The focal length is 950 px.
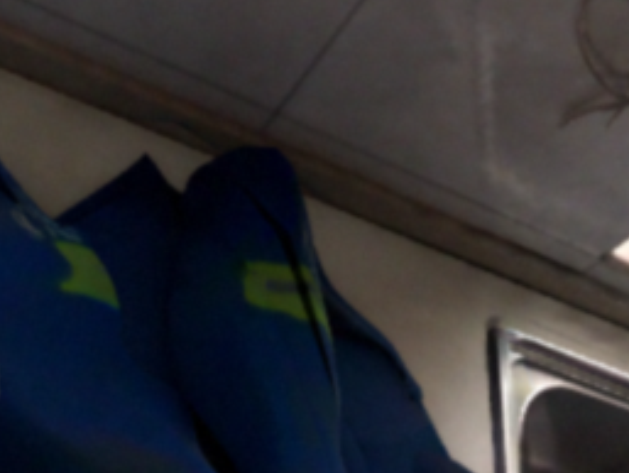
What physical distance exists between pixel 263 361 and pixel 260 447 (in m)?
0.07

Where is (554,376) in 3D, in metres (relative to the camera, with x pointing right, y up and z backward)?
(0.288, -0.169, -1.135)

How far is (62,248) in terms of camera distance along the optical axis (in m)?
0.83

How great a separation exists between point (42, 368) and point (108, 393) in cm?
5.4

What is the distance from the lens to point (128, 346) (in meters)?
0.80

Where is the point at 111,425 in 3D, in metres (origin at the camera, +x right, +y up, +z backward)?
(-0.155, -0.145, -0.726)

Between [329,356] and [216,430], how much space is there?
13.0 centimetres

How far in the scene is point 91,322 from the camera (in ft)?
2.60

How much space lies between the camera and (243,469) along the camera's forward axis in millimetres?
776

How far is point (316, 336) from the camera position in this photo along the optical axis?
86.8 cm

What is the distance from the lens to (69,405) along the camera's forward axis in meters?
0.72

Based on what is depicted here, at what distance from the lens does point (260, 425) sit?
2.560 feet

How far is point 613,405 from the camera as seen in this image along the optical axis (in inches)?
46.25

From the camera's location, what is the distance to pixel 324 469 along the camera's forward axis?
796 mm

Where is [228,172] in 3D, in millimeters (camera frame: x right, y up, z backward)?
(-84, 61, -940)
